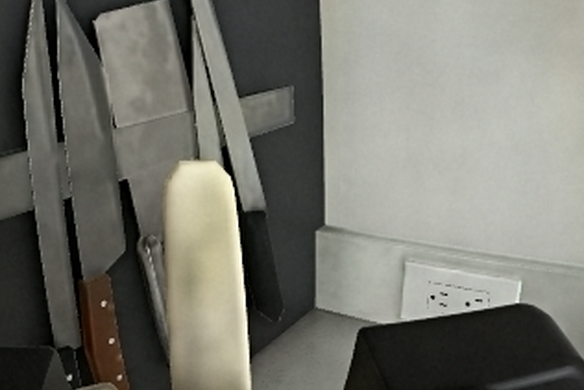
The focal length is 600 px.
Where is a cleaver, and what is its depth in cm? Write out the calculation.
Location: (135, 82)
Opposite edges: (128, 7), (154, 117)
Size in the image = √((154 − 128)² + (117 − 7)²) = 113 px
Physical size ≈ 8.3 cm
Distance = focal length × physical size / size in the image = 600 × 8.3 / 113 = 44.1 cm
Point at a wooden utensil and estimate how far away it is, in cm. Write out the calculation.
Location: (193, 255)
Opposite edges: (166, 298), (245, 293)
Size in the image = √((245 − 166)² + (298 − 293)²) = 79 px
Physical size ≈ 1.9 cm
Distance = focal length × physical size / size in the image = 600 × 1.9 / 79 = 14.4 cm
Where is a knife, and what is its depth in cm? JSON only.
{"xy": [268, 283], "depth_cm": 57.5}
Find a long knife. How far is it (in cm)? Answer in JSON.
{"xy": [39, 169], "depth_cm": 36.2}
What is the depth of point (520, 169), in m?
0.538
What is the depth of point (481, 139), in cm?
56.0
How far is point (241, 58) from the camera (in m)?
0.538
